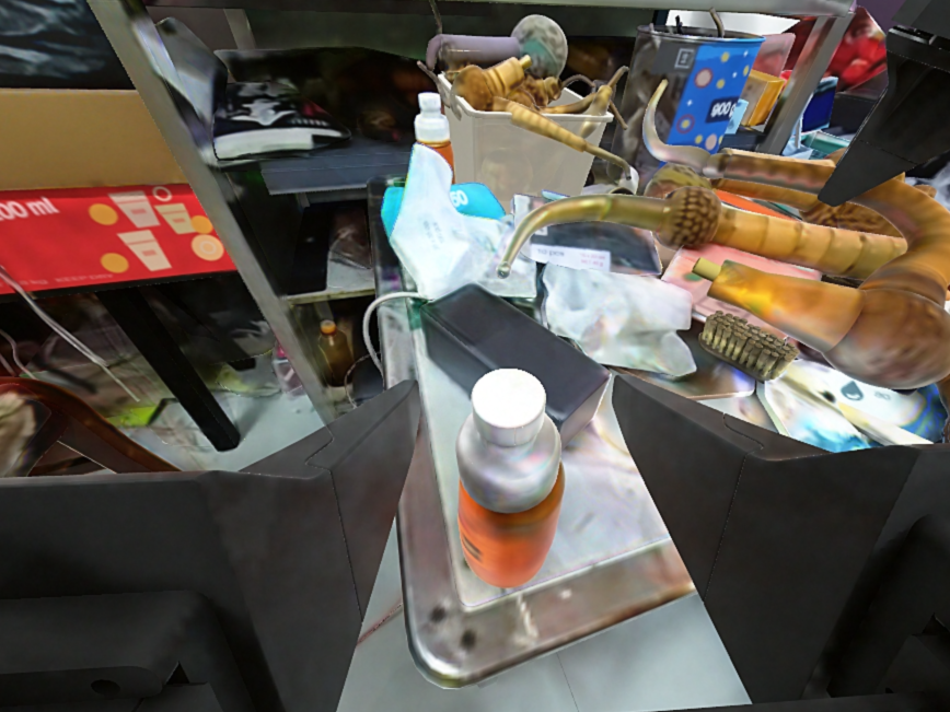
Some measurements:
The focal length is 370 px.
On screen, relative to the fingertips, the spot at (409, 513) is lower.
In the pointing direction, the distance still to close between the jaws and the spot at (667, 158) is 15.4cm.
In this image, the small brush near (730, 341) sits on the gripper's right.
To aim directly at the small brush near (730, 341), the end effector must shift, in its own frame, down.
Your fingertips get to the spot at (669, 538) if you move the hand 8.9cm to the right, 11.9cm down and 4.4cm forward.
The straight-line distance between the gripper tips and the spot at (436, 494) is 13.2cm.
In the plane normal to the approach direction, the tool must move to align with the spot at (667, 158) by 10.8cm to the right and 8.0cm up.
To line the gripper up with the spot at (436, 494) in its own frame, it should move 4.0cm to the left and 10.5cm down.
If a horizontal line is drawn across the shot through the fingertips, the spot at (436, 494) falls below it.
